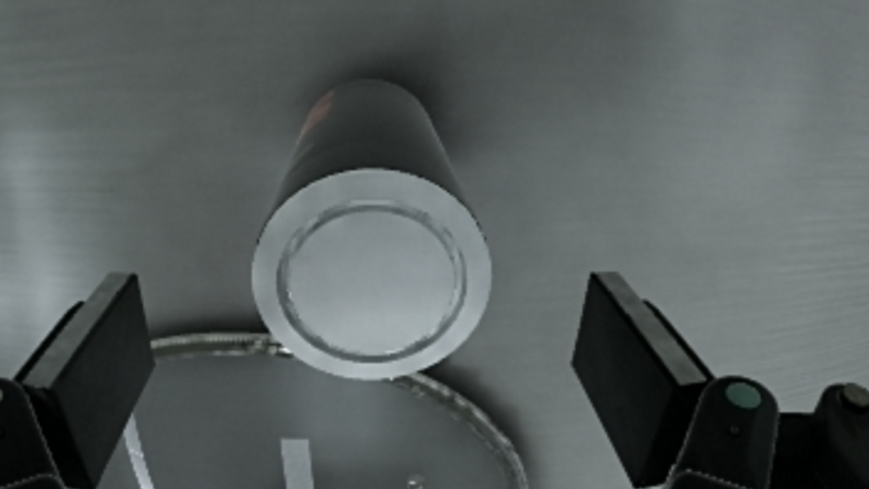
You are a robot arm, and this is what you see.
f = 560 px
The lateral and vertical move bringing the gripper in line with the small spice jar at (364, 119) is zero millimetres to the right and thirty-four millimetres up.
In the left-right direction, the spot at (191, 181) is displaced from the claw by fifty-seven millimetres to the left.
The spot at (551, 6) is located one hundred six millimetres from the end effector's fingertips.
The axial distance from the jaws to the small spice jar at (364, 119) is thirteen millimetres.
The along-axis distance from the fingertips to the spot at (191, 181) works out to sixty-nine millimetres.
